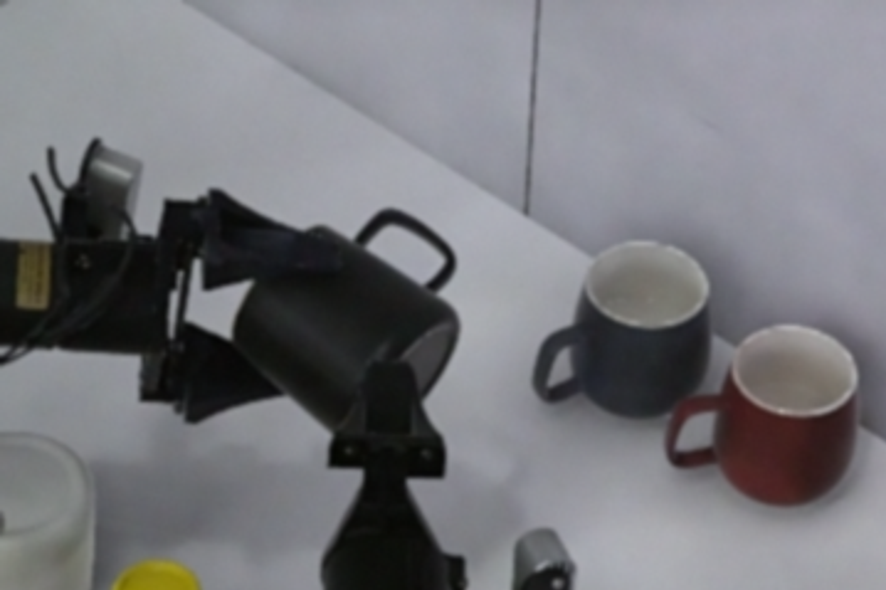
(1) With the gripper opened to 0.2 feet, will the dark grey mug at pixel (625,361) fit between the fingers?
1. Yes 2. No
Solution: 2.
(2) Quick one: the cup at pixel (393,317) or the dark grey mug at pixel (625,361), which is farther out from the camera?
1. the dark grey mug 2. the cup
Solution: 1.
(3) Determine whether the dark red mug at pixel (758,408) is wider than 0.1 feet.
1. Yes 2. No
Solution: 1.
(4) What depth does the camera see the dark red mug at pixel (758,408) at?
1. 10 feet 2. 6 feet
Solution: 2.
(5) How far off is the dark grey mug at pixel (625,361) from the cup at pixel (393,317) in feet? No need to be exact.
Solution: 1 foot
